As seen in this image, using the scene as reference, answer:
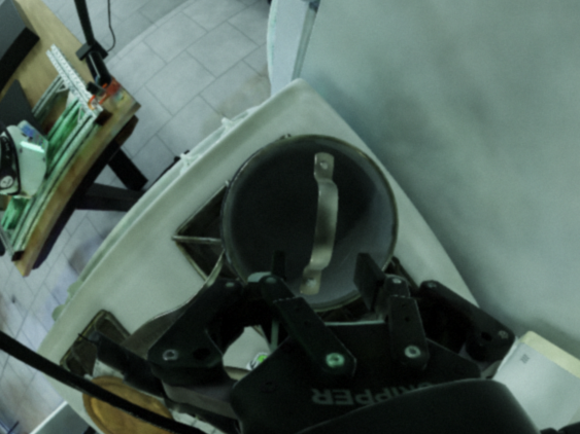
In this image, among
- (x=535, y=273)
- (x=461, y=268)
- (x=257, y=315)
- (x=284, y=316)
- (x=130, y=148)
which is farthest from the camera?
(x=130, y=148)

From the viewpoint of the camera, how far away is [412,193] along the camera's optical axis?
409mm

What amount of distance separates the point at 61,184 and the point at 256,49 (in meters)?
1.203

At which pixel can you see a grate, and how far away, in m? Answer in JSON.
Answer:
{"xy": [209, 241], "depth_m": 0.312}

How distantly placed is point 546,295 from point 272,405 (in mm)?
402

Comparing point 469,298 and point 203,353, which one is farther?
point 469,298

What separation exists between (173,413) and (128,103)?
0.640 meters

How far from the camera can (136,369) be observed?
0.285 feet

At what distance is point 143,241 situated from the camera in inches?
13.34

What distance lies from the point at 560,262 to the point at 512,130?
6.72 inches

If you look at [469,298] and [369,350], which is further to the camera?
[469,298]

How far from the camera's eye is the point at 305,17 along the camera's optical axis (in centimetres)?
27.6

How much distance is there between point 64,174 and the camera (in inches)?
18.77

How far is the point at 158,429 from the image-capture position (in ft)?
0.949

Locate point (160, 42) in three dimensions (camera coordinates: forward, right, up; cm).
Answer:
(119.7, -76.7, 104.3)

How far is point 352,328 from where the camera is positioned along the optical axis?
0.293 ft

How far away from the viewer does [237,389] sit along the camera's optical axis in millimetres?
61

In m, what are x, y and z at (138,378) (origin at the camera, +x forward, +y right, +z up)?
(0.085, -0.065, -0.070)
